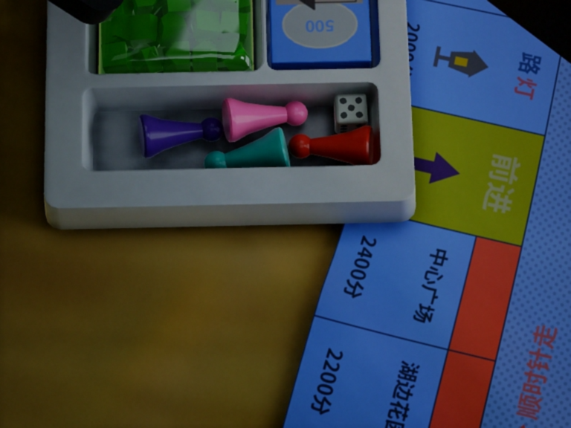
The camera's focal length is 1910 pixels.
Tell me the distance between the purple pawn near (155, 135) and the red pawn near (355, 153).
approx. 62mm
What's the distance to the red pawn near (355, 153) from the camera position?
approx. 585mm
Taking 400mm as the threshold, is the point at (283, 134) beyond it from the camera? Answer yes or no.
yes
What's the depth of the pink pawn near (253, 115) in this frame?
approx. 590mm
